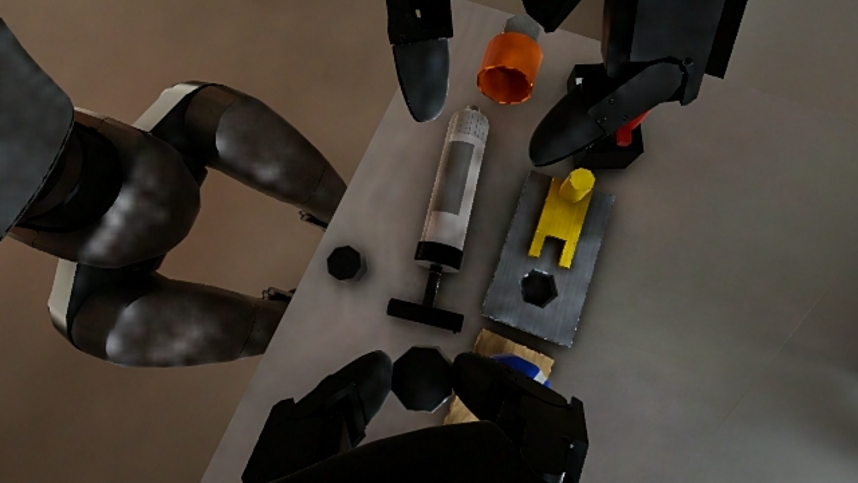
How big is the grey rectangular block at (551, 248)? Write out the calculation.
Real size ~ 12.8 cm
Opposite edges: (524, 331), (579, 167)
Apparent size = sqrt((579 - 524)**2 + (331 - 167)**2) = 173 px
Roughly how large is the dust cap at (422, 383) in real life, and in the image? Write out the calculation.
Real size ~ 2.9 cm
Opposite edges: (422, 345), (422, 411)
Apparent size = 411 - 345 = 66 px
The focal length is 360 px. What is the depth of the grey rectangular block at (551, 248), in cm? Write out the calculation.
Distance = focal length * real size / apparent size = 360 * 12.8 / 173 = 26.6 cm
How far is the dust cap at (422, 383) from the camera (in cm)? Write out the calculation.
Distance = focal length * real size / apparent size = 360 * 2.9 / 66 = 15.8 cm
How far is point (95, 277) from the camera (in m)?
0.350
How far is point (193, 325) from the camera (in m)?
0.403
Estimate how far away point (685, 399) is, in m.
0.271
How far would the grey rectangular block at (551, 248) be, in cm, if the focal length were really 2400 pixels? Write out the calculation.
Distance = focal length * real size / apparent size = 2400 * 12.8 / 173 = 177.6 cm
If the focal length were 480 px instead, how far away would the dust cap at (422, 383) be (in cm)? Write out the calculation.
Distance = focal length * real size / apparent size = 480 * 2.9 / 66 = 21.1 cm
